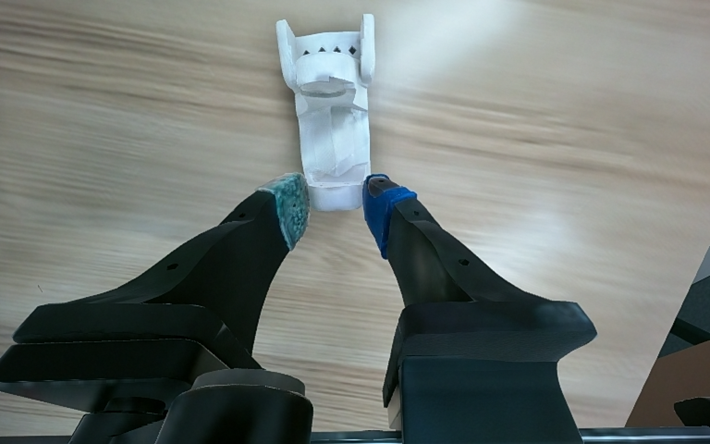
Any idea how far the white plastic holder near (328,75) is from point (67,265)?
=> approximately 8.6 inches
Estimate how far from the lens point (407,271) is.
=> approximately 3.3 inches
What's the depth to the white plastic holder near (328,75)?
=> approximately 3.6 inches
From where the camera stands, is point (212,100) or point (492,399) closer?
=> point (492,399)
